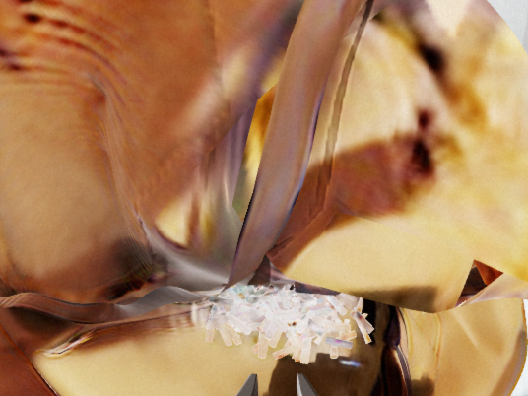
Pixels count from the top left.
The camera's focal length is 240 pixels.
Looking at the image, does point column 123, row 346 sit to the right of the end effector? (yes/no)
No.

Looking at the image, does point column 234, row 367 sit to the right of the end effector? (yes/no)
No.

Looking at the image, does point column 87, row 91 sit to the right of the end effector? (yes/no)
No.

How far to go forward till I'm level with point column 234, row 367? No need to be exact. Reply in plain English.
To be level with point column 234, row 367, the gripper must still advance 1 in.

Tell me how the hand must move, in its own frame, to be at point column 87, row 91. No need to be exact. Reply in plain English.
The fingertips will meet point column 87, row 91 after a gripper-frame move of 4 in left, 6 in up and 1 in forward.

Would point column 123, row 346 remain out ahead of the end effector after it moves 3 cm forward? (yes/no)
No.

